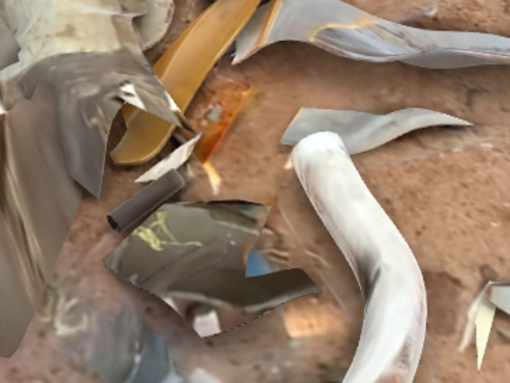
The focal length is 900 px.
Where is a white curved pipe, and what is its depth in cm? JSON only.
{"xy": [390, 352], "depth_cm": 57.1}
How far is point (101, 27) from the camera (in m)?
0.760
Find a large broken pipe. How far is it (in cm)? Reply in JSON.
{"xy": [84, 52], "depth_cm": 73.9}
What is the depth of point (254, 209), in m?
0.663
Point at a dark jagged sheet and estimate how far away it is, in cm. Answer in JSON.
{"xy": [205, 244], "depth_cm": 65.3}
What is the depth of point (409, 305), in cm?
59.0
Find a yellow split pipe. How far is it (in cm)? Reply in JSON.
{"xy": [229, 21], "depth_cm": 78.6}
